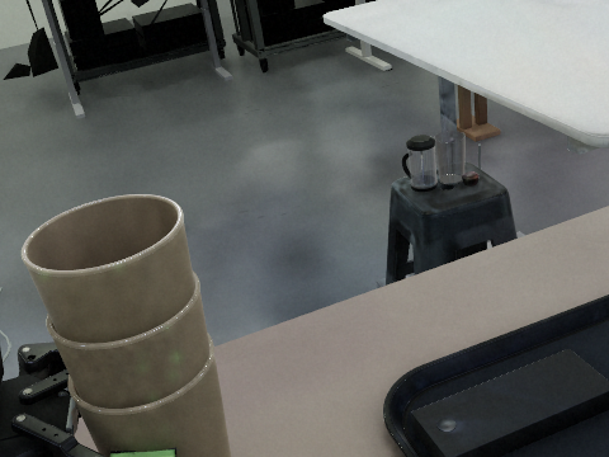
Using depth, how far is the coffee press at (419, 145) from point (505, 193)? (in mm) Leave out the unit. 252
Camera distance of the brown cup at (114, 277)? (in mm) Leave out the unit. 375
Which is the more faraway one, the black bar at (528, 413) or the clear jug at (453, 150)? clear jug
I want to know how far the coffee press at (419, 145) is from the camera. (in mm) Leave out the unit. 1911
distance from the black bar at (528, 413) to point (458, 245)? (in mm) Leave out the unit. 1352
